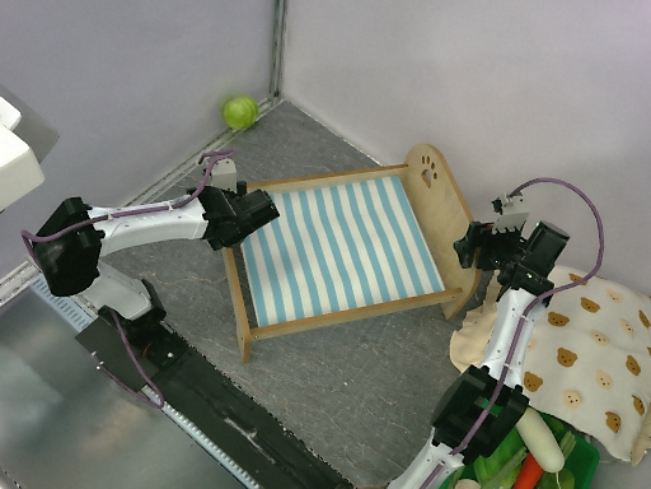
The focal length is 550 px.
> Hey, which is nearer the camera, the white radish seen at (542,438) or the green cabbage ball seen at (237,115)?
The white radish
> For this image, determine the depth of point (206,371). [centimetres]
114.3 cm
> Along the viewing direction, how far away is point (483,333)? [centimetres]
119.6 cm
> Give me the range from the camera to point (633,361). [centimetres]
109.8 cm
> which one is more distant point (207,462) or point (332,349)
Point (332,349)
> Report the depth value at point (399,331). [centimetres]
125.7 cm
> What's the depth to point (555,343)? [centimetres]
111.1 cm
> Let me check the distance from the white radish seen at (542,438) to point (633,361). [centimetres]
24.4 cm
